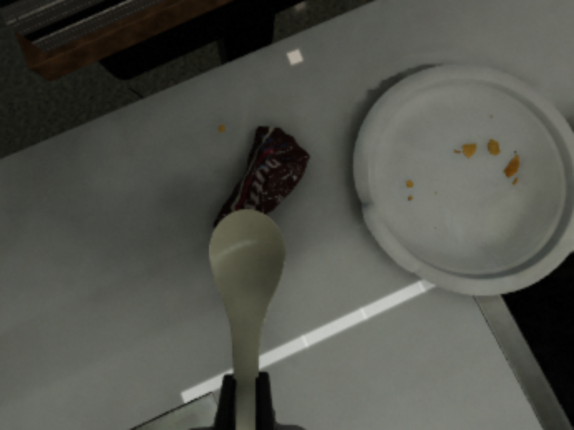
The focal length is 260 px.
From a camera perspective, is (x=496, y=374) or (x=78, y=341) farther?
(x=496, y=374)

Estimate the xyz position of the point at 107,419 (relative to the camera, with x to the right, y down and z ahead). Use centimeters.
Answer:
(-11.9, 12.8, 17.3)

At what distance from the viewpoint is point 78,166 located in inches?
6.36

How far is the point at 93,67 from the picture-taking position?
3.021 ft

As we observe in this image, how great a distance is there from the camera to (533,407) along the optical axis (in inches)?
8.15

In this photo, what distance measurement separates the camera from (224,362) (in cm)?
18.1

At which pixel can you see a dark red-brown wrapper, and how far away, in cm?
(271, 153), 16.5 cm

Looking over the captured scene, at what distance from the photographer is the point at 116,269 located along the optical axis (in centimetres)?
16.9

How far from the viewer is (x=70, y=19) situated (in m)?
0.175

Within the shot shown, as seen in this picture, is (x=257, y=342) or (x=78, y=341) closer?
(x=257, y=342)

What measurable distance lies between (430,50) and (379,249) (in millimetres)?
152

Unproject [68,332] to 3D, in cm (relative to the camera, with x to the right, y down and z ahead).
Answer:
(-14.8, 7.6, 16.7)

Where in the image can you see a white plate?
(427, 186)

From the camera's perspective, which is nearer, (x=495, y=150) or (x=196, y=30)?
(x=495, y=150)

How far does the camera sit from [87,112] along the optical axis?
3.044 ft

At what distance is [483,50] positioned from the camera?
0.648 feet

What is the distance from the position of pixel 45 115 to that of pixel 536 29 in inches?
56.48

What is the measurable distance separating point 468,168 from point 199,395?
236 millimetres

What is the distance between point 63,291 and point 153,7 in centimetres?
25.5
